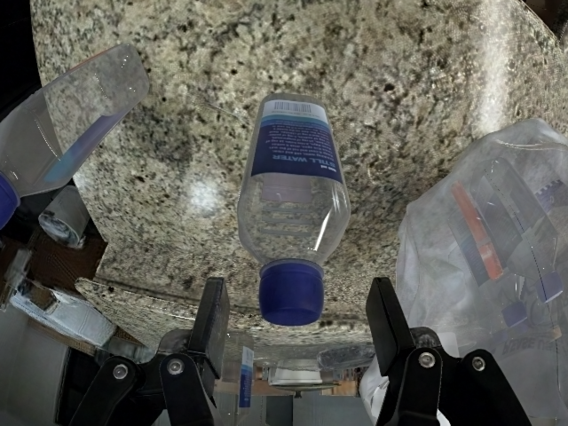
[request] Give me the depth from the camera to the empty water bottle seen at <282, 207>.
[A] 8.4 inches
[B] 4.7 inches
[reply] B
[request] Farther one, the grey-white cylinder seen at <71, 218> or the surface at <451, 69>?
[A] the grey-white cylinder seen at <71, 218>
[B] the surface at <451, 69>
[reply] A
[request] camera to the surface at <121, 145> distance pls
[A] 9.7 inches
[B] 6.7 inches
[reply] A
